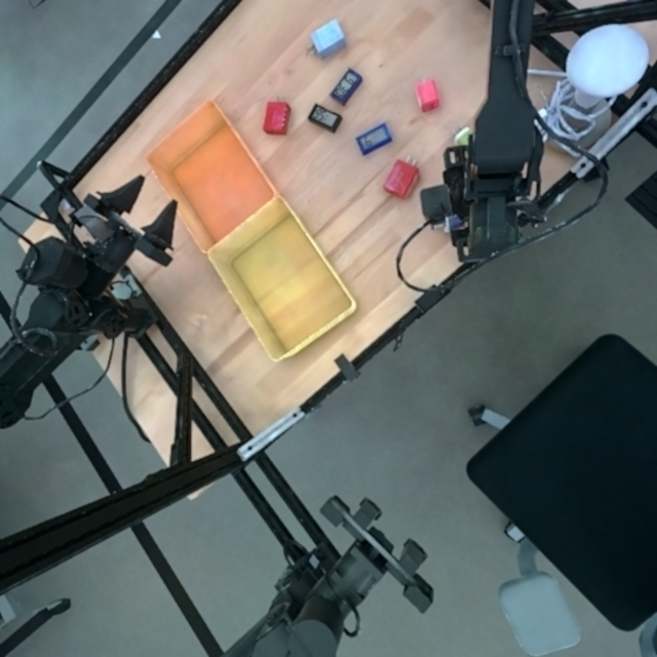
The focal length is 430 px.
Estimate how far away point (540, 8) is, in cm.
74.8
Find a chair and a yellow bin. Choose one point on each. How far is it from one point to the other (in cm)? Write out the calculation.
Chair: pixel (562, 494), depth ~ 99.2 cm
Yellow bin: pixel (294, 285), depth ~ 83.7 cm
Difference across the image ~ 75.8 cm
Depth difference = 99.2 - 83.7 = 15.5 cm
Distance = sqrt(difference across the image**2 + depth difference**2) = sqrt(75.8**2 + 15.5**2) = 77.4 cm
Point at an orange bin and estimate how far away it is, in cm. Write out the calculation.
Location: (204, 162)
Edges: (176, 128), (241, 224)
Apparent span = sqrt((241 - 176)**2 + (224 - 128)**2) = 116 px
True span ~ 22.5 cm
Depth = focal length * true span / apparent span = 430 * 22.5 / 116 = 83.4 cm
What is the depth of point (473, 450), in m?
1.521
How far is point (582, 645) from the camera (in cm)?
139.9
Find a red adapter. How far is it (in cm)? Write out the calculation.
Location: (404, 184)
Edges: (393, 194), (409, 164)
Apparent span = sqrt((409 - 393)**2 + (194 - 164)**2) = 34 px
True span ~ 5.8 cm
Depth = focal length * true span / apparent span = 430 * 5.8 / 34 = 73.4 cm
